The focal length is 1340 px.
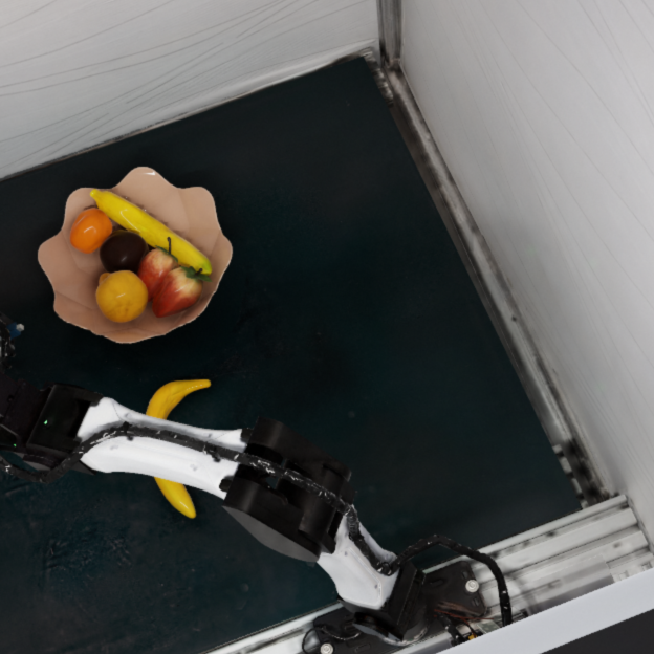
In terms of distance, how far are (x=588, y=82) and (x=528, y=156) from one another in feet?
0.938

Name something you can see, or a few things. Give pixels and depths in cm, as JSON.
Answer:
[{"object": "red fruit", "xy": [165, 303], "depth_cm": 171.5}, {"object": "orange fruit", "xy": [93, 232], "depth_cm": 174.8}, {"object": "large yellow banana", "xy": [165, 402], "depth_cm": 169.7}, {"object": "yellow fruit", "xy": [133, 219], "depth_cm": 177.7}]

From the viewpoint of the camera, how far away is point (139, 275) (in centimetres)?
175.3

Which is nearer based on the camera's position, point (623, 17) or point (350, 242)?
point (623, 17)

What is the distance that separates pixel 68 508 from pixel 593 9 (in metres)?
0.900

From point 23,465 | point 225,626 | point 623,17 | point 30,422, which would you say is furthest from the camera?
point 23,465

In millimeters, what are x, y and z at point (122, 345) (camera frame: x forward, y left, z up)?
(1760, 268, -24)

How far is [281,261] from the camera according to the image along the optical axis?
1.793m

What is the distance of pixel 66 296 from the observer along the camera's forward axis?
5.731 ft

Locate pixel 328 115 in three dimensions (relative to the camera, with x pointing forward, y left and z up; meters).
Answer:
(1.881, -0.002, 0.293)

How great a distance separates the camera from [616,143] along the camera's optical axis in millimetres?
1238

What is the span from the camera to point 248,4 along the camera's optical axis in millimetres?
1770

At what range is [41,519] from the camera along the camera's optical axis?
166.9 cm

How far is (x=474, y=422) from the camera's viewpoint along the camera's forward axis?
1.677 m

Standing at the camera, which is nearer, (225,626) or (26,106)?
(225,626)

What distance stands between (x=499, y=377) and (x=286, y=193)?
1.285 ft

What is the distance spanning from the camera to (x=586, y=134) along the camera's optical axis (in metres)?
1.311

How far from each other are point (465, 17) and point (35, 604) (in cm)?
86.6
